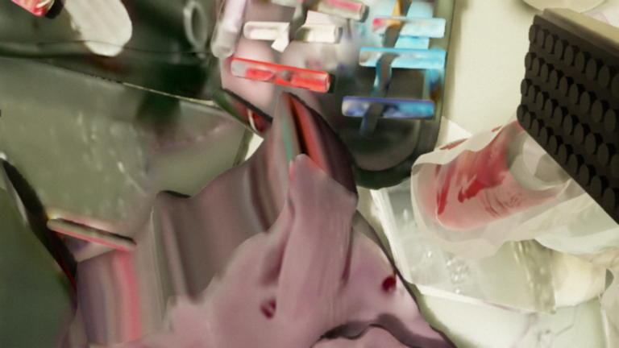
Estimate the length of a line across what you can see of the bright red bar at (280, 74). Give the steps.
Real size ≈ 6.1 cm
Endpoints: (230, 66), (329, 83)
Size in pixels = √((329 − 230)² + (83 − 66)²) = 100 px
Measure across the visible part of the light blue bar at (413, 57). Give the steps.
Real size ≈ 4.7 cm
Endpoints: (359, 56), (444, 59)
Size in pixels = √((444 − 359)² + (59 − 56)²) = 85 px
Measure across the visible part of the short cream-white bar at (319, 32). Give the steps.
Real size ≈ 2.5 cm
Endpoints: (295, 31), (338, 33)
Size in pixels = √((338 − 295)² + (33 − 31)²) = 43 px
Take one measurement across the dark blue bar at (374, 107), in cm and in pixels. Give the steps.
Real size ≈ 5.0 cm
Endpoints: (341, 106), (433, 110)
Size in pixels = √((433 − 341)² + (110 − 106)²) = 92 px
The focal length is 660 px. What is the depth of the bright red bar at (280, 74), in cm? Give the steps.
Depth = focal length × real size / size in pixels = 660 × 6.1 / 100 = 40.3 cm
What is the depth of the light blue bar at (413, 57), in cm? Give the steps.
Depth = focal length × real size / size in pixels = 660 × 4.7 / 85 = 36.5 cm
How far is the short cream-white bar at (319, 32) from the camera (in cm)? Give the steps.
Depth = focal length × real size / size in pixels = 660 × 2.5 / 43 = 38.4 cm
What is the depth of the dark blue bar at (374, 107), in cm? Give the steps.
Depth = focal length × real size / size in pixels = 660 × 5.0 / 92 = 35.9 cm
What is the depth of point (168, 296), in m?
0.342
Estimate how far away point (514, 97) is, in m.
0.426
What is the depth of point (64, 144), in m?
0.405
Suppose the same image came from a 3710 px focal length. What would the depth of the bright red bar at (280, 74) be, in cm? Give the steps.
Depth = focal length × real size / size in pixels = 3710 × 6.1 / 100 = 226.3 cm
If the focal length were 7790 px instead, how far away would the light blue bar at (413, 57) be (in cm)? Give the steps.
Depth = focal length × real size / size in pixels = 7790 × 4.7 / 85 = 430.7 cm
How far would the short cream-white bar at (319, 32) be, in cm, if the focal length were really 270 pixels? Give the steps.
Depth = focal length × real size / size in pixels = 270 × 2.5 / 43 = 15.7 cm
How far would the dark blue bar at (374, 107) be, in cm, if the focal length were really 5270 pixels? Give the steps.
Depth = focal length × real size / size in pixels = 5270 × 5.0 / 92 = 286.4 cm
